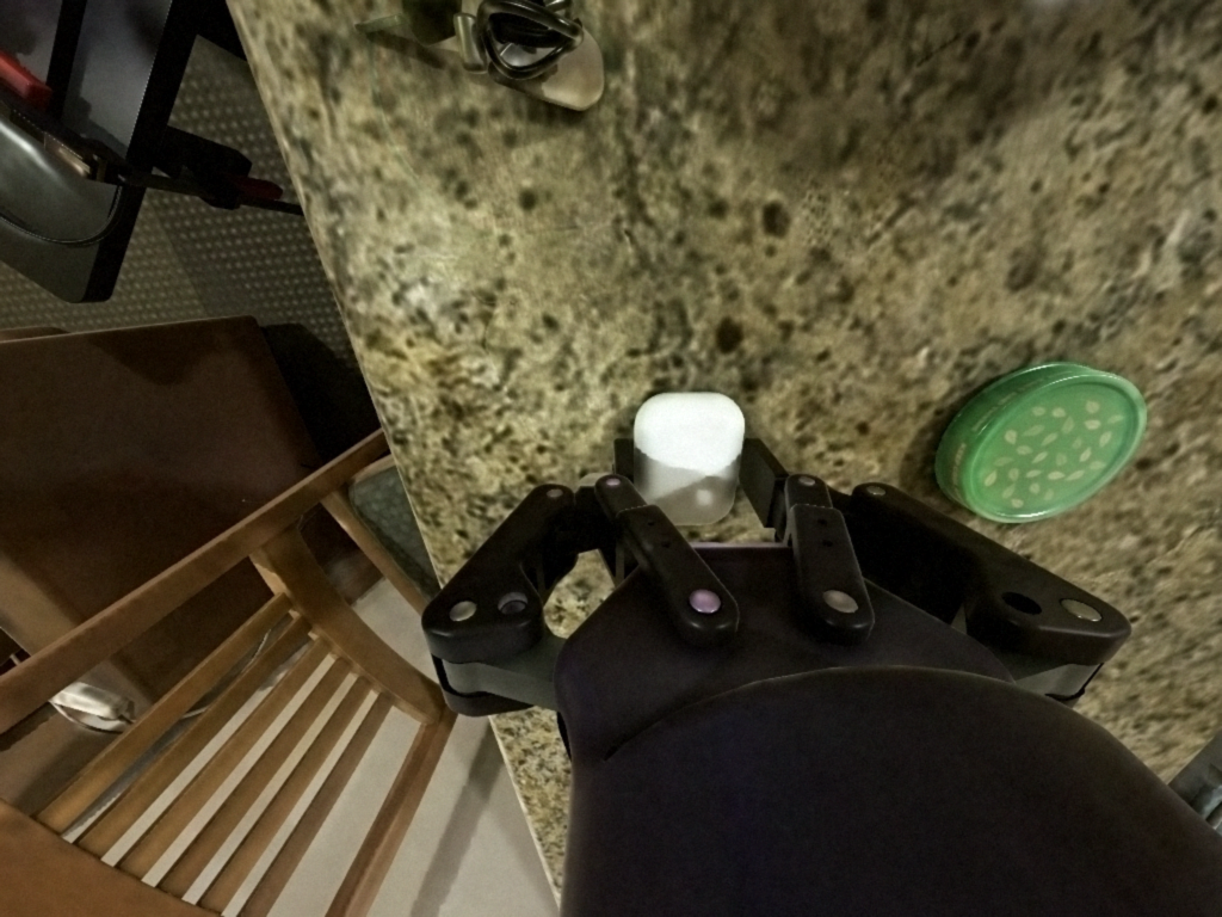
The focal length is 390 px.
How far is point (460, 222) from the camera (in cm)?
13.9
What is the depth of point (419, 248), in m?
0.143
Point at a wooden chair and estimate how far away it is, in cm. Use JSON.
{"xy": [350, 487], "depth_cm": 63.4}
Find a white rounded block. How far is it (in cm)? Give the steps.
Pixel: (683, 459)
Endpoints: (689, 393), (689, 525)
Size in the image = 525 - 393 = 132 px
Real size: about 5.7 cm
Depth = focal length * real size / size in the image = 390 * 5.7 / 132 = 16.8 cm
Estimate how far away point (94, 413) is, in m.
0.672
